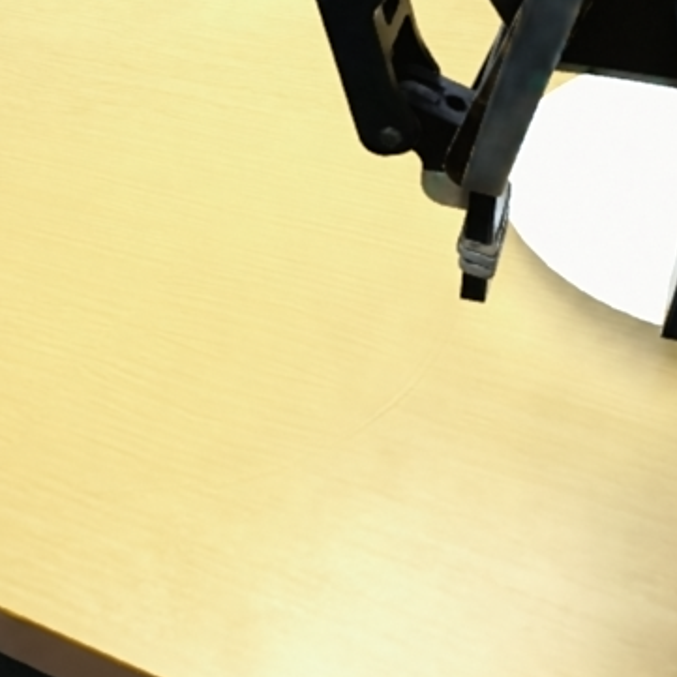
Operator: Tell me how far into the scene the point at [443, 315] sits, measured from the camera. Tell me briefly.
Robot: I'd say 51.1 cm.
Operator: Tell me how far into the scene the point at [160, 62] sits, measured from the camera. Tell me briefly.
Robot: I'd say 68.6 cm.
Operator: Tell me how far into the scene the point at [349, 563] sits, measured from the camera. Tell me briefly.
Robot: I'd say 42.1 cm.
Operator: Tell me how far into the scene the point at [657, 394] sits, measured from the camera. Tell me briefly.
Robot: I'd say 47.0 cm.
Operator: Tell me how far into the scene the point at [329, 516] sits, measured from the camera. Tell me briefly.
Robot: I'd say 43.7 cm.
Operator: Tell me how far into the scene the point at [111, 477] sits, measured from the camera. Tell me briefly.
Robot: I'd say 45.8 cm.
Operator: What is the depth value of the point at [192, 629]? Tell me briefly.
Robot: The depth is 40.5 cm.
